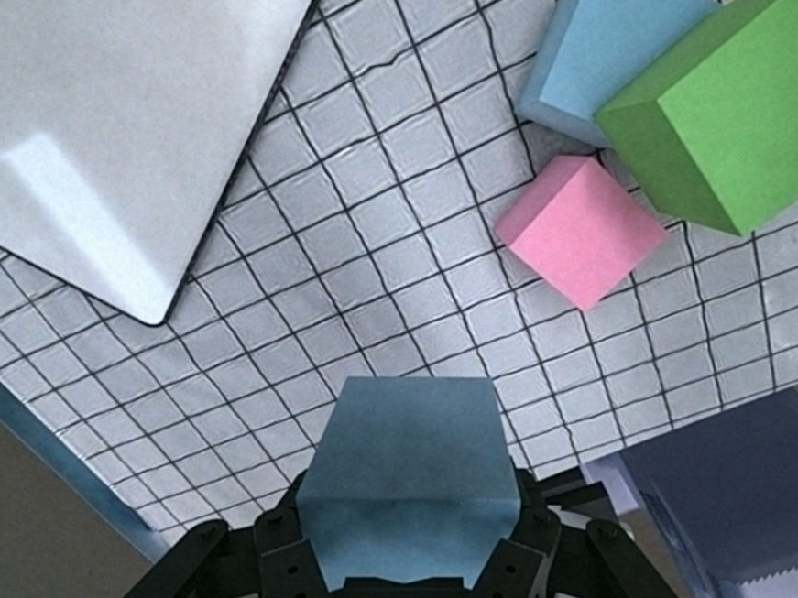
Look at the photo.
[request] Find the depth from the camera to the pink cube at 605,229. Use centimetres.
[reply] It's 22.9 centimetres away.
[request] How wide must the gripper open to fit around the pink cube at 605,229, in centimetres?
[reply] roughly 9.2 centimetres
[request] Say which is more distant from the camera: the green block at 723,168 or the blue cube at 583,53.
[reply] My answer is the blue cube.
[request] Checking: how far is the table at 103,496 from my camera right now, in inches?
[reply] It's about 16.0 inches away.
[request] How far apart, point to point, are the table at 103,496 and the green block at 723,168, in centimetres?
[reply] About 59.6 centimetres, straight-line.
